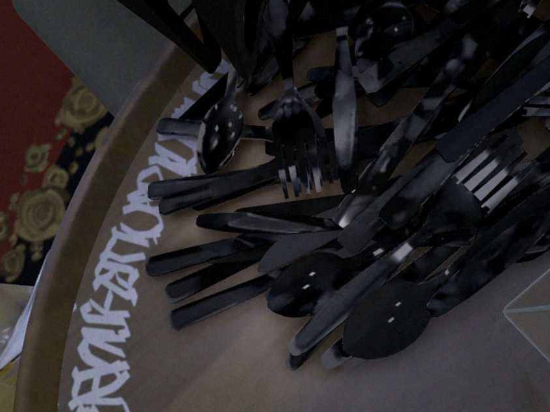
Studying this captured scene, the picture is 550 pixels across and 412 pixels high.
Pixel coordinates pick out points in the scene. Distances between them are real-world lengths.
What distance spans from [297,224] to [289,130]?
2.24 inches

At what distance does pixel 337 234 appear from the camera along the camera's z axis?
25.6cm

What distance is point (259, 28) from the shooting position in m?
0.252

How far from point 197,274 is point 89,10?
48.1cm

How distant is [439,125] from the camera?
25.4cm

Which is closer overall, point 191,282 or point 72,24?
point 191,282

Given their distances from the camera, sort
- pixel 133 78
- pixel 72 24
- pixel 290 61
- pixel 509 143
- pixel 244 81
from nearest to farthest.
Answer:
pixel 509 143 < pixel 290 61 < pixel 244 81 < pixel 133 78 < pixel 72 24

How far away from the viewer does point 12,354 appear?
1.163 feet

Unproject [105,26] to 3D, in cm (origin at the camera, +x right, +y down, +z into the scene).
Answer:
(-22.3, -23.6, 57.5)

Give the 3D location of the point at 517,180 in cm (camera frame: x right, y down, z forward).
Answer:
(12.4, -1.3, 21.5)

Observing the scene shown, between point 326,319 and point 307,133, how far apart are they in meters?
0.106

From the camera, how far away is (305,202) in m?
0.270

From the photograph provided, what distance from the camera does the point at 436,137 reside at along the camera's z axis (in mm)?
258

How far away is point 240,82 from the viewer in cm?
29.9

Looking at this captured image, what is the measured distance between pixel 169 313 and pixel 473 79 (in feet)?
0.755

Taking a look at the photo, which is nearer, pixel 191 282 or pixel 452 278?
pixel 452 278

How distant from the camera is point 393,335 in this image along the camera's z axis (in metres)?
0.221
